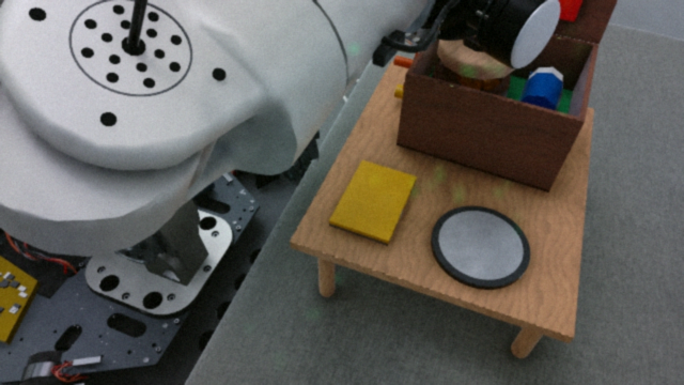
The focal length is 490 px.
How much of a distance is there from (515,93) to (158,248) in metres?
0.473

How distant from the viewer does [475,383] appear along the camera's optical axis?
0.379 meters

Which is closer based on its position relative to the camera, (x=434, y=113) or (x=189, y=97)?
(x=189, y=97)

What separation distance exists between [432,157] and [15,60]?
338 millimetres

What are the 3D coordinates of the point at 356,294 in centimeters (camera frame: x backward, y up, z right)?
(-43.8, -9.1, 1.3)

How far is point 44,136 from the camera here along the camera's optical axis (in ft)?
0.450

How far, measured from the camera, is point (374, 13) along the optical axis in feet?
0.686

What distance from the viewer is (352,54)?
0.653 ft

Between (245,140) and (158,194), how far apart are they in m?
0.058

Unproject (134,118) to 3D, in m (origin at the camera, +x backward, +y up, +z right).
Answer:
(-0.141, 0.021, -0.060)

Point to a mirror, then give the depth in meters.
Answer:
[468,257], 0.354 meters

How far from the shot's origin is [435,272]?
1.153 feet

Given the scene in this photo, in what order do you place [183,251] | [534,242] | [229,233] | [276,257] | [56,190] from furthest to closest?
[229,233]
[183,251]
[276,257]
[534,242]
[56,190]

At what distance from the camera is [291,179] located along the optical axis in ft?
2.901

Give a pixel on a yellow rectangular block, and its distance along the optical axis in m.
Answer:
[383,210], 0.379 m

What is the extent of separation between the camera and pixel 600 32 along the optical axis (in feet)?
1.318

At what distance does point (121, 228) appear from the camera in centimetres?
15.4

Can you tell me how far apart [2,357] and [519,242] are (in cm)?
65.1

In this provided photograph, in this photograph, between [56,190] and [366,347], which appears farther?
[366,347]
